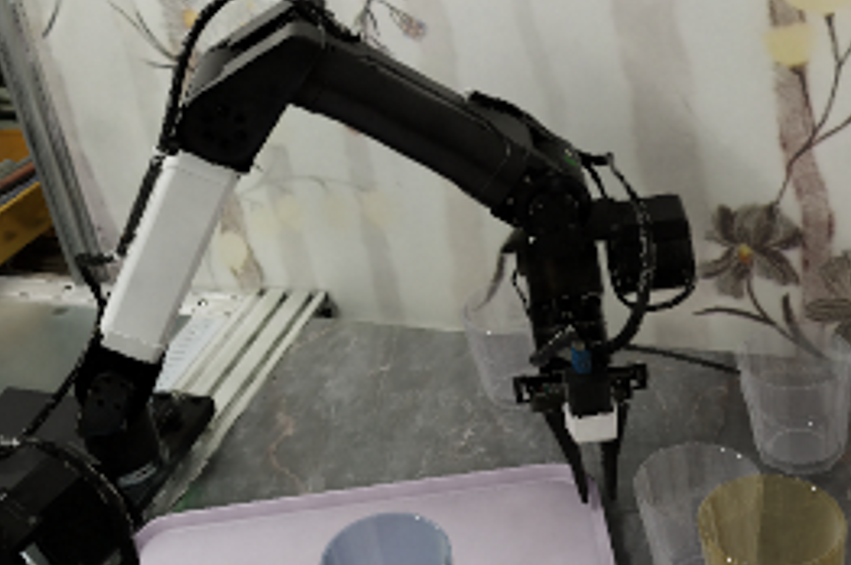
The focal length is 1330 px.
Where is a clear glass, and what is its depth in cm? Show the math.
Position in the image: (787, 430)
Opposite edges: (795, 325), (795, 474)
Apparent size = 474 - 325 = 149 px
Real size ≈ 11.4 cm
Distance = focal length · real size / apparent size = 1330 · 11.4 / 149 = 101.8 cm
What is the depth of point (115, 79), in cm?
138.3
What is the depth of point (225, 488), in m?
1.16
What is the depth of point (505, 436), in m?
1.14
